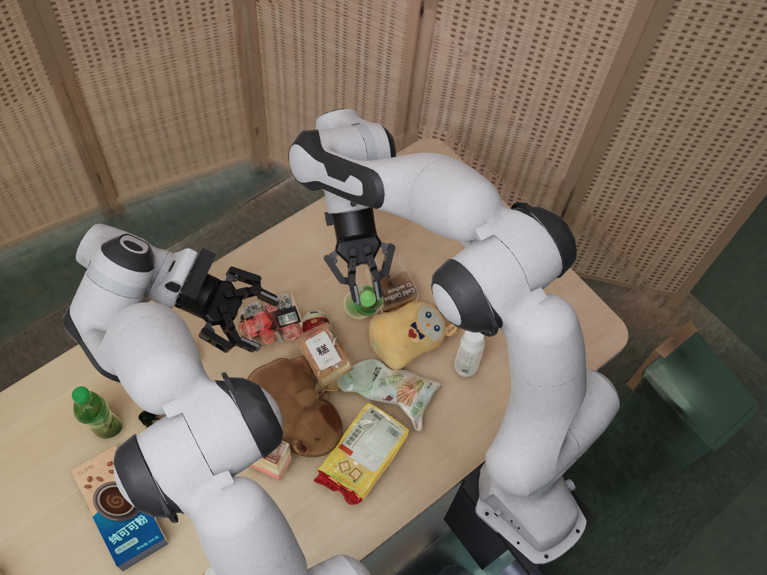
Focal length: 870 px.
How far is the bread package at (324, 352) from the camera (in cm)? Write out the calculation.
Physical size ≈ 11.5 cm
Endpoints: (310, 329), (339, 377)
Apparent size = sqrt((339 - 310)^2 + (377 - 329)^2) = 56 px
Depth = focal length * physical size / apparent size = 870 * 11.5 / 56 = 178.7 cm
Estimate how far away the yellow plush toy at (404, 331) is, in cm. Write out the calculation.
Physical size ≈ 16.3 cm
Endpoints: (373, 351), (438, 311)
Apparent size = sqrt((438 - 373)^2 + (351 - 311)^2) = 76 px
Depth = focal length * physical size / apparent size = 870 * 16.3 / 76 = 186.6 cm
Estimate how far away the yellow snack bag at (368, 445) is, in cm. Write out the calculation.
Physical size ≈ 18.0 cm
Endpoints: (336, 491), (390, 416)
Apparent size = sqrt((390 - 336)^2 + (491 - 416)^2) = 92 px
Depth = focal length * physical size / apparent size = 870 * 18.0 / 92 = 170.2 cm
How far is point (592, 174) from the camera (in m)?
2.268
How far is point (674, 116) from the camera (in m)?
2.029
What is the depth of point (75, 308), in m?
1.361
